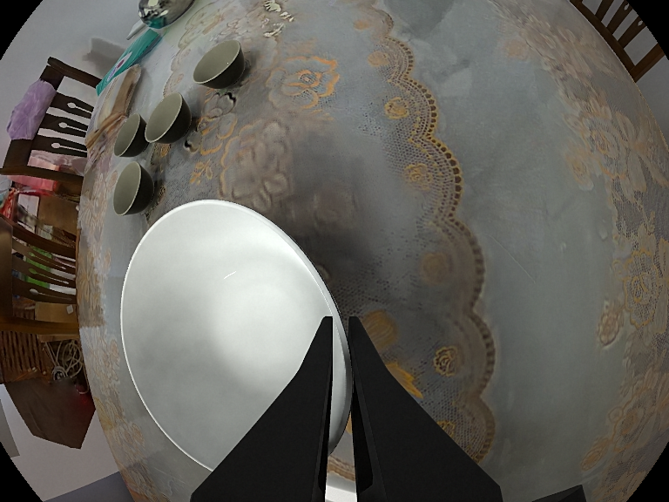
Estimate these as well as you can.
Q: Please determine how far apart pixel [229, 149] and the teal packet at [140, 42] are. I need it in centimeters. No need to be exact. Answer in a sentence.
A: In the real scene, pixel [229, 149] and the teal packet at [140, 42] are separated by 50 centimeters, point to point.
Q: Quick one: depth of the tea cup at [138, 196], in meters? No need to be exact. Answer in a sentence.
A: The range from the camera to the tea cup at [138, 196] is 0.21 meters.
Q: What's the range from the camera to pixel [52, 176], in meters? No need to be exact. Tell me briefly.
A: The distance from the camera to pixel [52, 176] is 0.44 meters.
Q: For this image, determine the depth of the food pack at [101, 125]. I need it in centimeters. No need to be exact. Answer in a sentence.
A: From the lens, the food pack at [101, 125] is about 29 centimeters away.
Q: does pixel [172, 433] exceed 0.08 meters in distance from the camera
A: yes
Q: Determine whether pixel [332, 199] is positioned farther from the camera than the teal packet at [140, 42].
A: no
